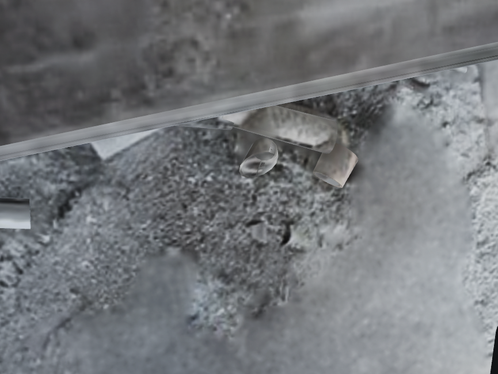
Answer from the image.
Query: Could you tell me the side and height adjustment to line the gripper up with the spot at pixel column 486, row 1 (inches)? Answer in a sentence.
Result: Adjust 3.2 inches to the right and 1.0 inches up.
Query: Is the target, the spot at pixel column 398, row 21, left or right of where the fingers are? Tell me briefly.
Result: Right, that's it.
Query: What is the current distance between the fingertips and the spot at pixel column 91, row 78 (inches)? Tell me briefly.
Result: Around 5.4 inches, I'd say.
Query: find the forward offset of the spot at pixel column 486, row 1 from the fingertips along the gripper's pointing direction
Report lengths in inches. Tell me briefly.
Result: Approximately 6.2 inches.
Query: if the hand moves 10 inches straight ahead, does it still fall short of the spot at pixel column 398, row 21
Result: nope
